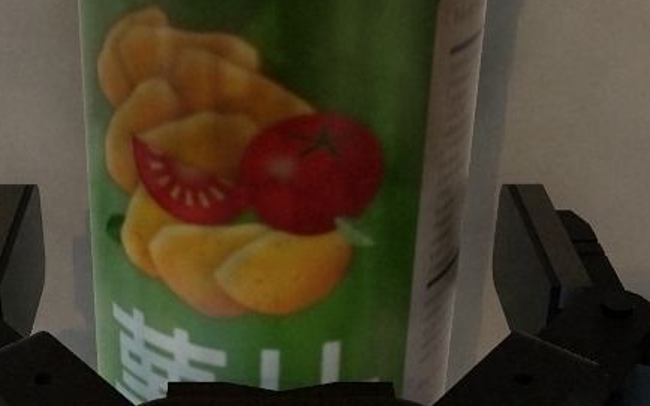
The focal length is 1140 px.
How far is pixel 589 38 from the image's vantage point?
0.233 m

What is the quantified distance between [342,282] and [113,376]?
0.166 feet

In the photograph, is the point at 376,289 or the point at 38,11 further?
the point at 38,11

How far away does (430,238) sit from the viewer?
18.6 cm

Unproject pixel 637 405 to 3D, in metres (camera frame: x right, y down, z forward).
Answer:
(0.046, 0.030, 0.174)

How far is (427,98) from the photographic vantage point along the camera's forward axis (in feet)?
0.560

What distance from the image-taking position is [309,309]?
179mm

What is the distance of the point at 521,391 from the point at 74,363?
5.8 cm

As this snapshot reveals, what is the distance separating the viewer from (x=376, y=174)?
0.171m

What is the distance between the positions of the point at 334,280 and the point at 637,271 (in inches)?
4.24

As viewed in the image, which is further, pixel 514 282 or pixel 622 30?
pixel 622 30

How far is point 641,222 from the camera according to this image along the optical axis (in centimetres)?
25.5

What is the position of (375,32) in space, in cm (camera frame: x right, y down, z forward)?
(0.7, -2.4, 16.0)

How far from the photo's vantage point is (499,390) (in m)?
0.148

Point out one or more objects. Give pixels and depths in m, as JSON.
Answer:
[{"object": "green chips container", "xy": [349, 90], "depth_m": 0.162}]

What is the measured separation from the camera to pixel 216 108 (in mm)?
163

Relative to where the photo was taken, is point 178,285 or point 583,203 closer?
point 178,285

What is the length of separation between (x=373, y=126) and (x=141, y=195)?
0.126 ft
